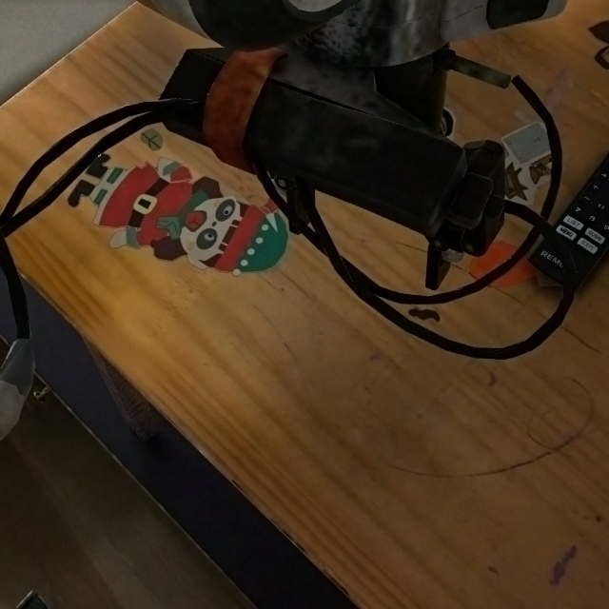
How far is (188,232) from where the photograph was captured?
75.8 centimetres

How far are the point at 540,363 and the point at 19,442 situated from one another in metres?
1.206

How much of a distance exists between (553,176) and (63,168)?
0.411m

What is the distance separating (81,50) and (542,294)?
396mm

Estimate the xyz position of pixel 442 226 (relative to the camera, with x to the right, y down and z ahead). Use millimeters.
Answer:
(75, -42, 593)

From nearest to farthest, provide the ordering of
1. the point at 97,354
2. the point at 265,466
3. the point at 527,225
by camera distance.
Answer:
the point at 265,466, the point at 527,225, the point at 97,354

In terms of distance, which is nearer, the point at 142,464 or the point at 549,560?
the point at 549,560

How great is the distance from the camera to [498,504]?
656 mm

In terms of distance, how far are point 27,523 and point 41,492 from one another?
0.169 feet

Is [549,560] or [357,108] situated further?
[549,560]

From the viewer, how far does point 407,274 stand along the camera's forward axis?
0.731 metres

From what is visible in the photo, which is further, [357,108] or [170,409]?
[170,409]

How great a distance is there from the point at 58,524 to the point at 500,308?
3.674 ft

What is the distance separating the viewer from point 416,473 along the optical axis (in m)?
0.668

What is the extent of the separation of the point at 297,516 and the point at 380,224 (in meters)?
0.211

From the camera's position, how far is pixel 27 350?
1.044ft

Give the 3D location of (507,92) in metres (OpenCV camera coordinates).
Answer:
(0.147, -0.153, 0.792)

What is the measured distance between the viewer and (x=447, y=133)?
779 millimetres

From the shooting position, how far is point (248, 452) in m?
0.682

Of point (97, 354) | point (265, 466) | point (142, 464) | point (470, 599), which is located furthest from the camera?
point (142, 464)

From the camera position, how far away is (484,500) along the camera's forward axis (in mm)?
657

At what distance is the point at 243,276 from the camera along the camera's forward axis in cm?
73.9

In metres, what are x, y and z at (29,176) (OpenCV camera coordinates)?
(-0.124, -0.058, 0.494)
